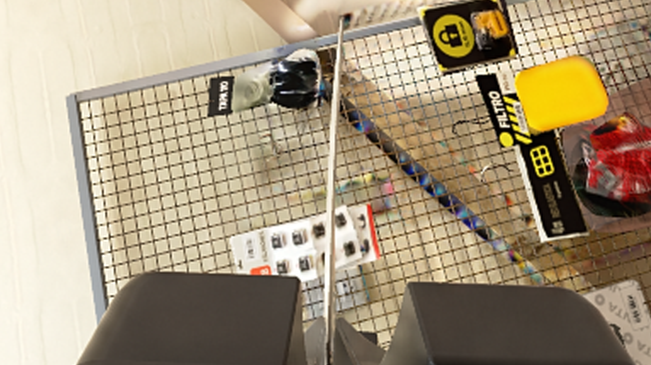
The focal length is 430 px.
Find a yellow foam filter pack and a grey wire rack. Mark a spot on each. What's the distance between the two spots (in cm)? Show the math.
Yellow foam filter pack: pixel (519, 101), depth ≈ 81.2 cm
Grey wire rack: pixel (388, 29), depth ≈ 84.8 cm
Difference across the image ≈ 28.0 cm
Depth difference = 84.8 - 81.2 = 3.6 cm
Distance = √(difference across the image² + depth difference²) = √(28.0² + 3.6²) = 28.2 cm
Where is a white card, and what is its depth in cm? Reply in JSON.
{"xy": [371, 255], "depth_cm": 76.5}
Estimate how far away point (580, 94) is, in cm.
81.4
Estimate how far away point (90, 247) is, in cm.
74.5
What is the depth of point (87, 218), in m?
0.753
